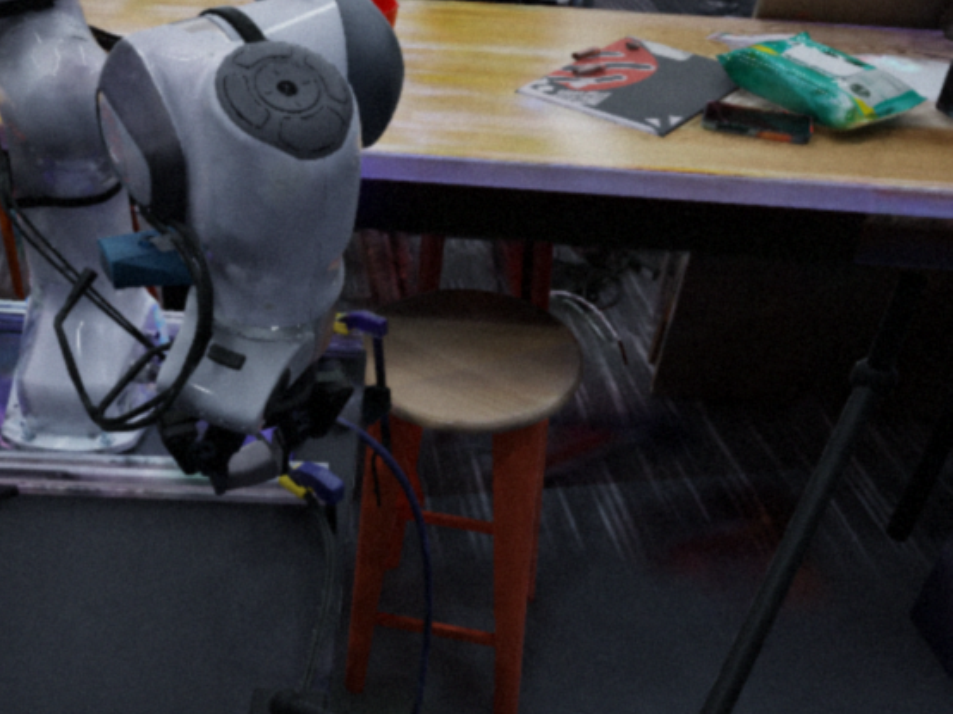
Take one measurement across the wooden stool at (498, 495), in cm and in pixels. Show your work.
True size ~ 62.9 cm
Opposite edges: (474, 289), (519, 676)
Size in pixels = sqrt((519 - 474)**2 + (676 - 289)**2) = 390 px
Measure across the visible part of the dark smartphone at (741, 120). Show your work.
True size ~ 13.8 cm
Opposite edges: (701, 114), (811, 131)
Size in pixels = sqrt((811 - 701)**2 + (131 - 114)**2) = 111 px
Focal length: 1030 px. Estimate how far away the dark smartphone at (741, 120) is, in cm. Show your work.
Depth = focal length * true size / size in pixels = 1030 * 13.8 / 111 = 128.1 cm
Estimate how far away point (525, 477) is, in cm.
143.0
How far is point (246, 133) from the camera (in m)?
0.485
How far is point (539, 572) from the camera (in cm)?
199.6
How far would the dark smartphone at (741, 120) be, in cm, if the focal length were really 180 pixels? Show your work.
Depth = focal length * true size / size in pixels = 180 * 13.8 / 111 = 22.4 cm
